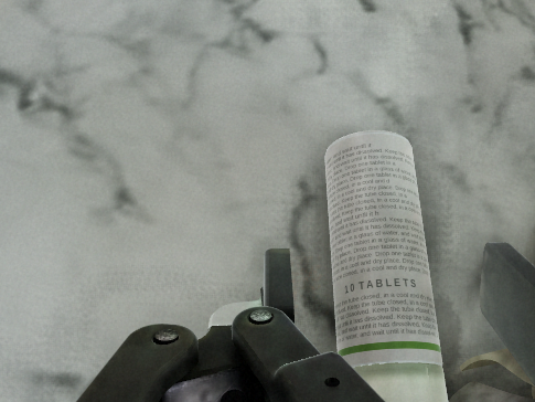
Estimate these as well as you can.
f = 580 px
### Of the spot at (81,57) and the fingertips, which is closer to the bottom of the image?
The fingertips.

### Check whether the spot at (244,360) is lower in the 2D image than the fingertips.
Yes.

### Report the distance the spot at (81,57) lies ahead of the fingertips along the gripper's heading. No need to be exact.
Roughly 3 inches.

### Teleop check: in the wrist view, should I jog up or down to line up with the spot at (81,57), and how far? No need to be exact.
Up: 2 inches.

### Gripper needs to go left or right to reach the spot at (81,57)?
Left.

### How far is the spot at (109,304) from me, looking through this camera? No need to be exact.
Roughly 7 inches.

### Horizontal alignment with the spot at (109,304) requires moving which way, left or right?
Left.

